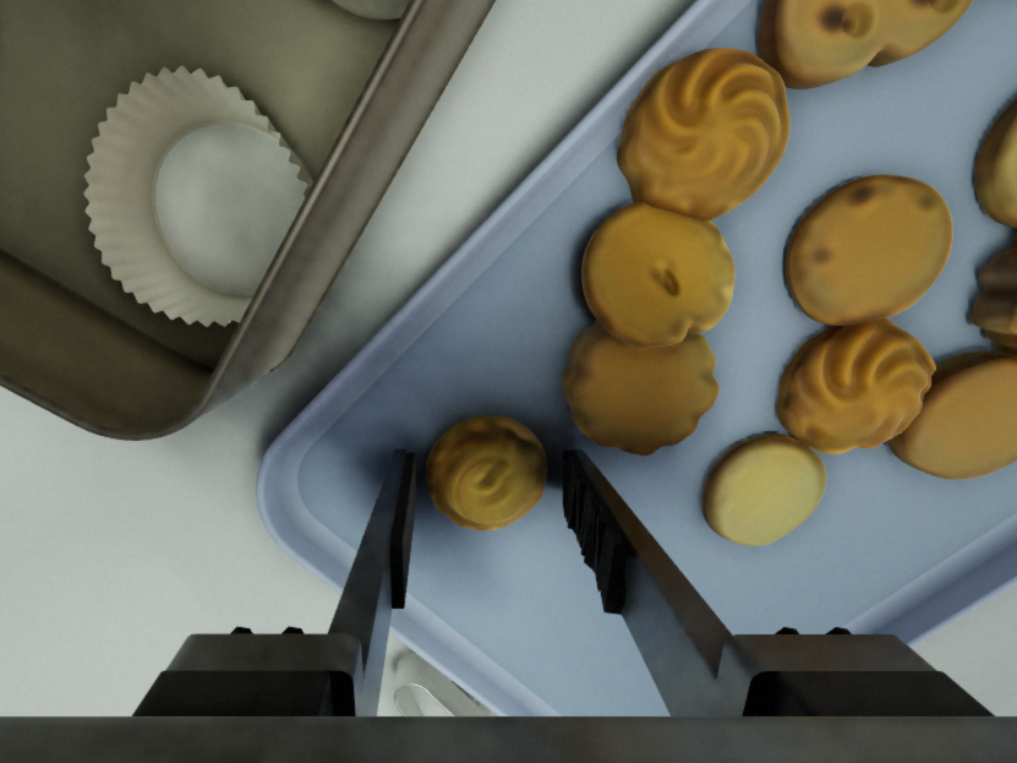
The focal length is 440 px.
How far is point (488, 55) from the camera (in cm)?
12.5
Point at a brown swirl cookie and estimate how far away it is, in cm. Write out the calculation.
Pixel: (728, 109)
Edges: (629, 110), (784, 152)
Apparent size = sqrt((784 - 629)^2 + (152 - 110)^2) = 161 px
Real size ≈ 4.2 cm
Distance = focal length * real size / apparent size = 440 * 4.2 / 161 = 11.5 cm
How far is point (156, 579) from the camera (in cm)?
17.4
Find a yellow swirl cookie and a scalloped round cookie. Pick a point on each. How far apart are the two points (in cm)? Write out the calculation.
Yellow swirl cookie: at (487, 454), depth ≈ 13.9 cm
Scalloped round cookie: at (668, 380), depth ≈ 13.2 cm
Difference across the image ≈ 5.8 cm
Depth difference = 13.9 - 13.2 = 0.7 cm
Straight-line distance = sqrt(difference across the image^2 + depth difference^2) = sqrt(5.8^2 + 0.7^2) = 5.8 cm
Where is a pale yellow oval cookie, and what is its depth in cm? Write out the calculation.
Pixel: (764, 508)
Edges: (717, 533), (806, 444)
Apparent size = sqrt((806 - 717)^2 + (533 - 444)^2) = 126 px
Real size ≈ 4.2 cm
Distance = focal length * real size / apparent size = 440 * 4.2 / 126 = 14.7 cm
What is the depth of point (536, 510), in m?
0.159
